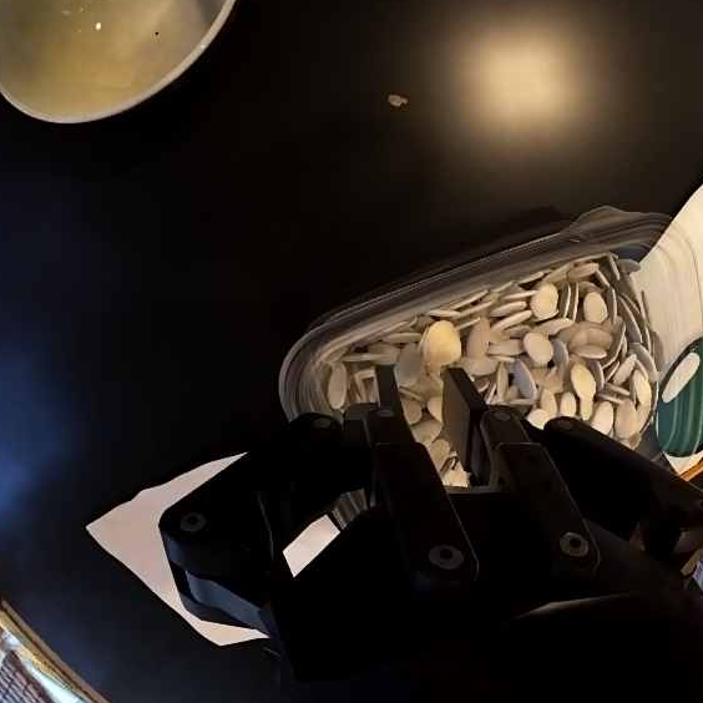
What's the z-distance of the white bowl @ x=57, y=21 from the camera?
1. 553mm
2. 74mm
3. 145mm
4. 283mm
3

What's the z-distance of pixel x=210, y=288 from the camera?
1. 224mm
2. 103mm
1

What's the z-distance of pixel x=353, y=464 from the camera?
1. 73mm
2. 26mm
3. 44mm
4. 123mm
4

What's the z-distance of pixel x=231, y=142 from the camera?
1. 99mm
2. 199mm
2

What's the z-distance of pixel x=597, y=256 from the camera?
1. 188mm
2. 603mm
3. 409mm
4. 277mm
1

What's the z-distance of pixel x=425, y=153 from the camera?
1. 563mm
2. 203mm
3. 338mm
2

